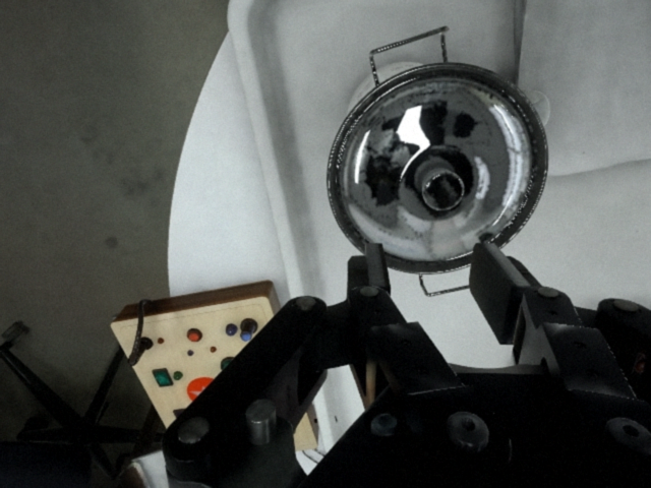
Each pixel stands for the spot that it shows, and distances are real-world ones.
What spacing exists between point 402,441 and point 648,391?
7.3 cm

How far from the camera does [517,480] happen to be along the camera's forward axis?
70mm

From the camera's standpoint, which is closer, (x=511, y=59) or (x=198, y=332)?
(x=511, y=59)

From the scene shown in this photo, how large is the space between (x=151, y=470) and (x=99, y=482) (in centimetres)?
87.0

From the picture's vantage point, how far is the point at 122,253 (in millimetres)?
1224

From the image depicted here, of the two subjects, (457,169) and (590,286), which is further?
(590,286)

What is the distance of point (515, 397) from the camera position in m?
0.088

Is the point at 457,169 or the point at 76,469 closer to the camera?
the point at 457,169

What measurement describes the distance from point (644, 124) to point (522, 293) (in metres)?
0.248

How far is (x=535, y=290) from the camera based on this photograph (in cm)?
12.4

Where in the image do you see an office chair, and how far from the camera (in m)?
(28, 454), 0.960 m

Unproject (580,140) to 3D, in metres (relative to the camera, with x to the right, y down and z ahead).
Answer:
(0.176, -0.071, 0.293)

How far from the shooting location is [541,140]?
0.185 metres

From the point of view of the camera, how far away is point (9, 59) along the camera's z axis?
1.000 metres

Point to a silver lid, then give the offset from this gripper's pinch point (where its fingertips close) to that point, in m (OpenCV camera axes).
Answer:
(396,156), offset (-0.009, -0.047, 0.016)

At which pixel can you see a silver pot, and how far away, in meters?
(453,65), 0.172 meters

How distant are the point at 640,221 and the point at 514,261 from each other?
267mm

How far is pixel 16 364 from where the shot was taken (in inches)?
50.82

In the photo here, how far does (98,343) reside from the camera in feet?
4.512

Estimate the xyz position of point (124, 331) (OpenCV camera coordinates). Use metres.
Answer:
(-0.182, 0.080, 0.383)
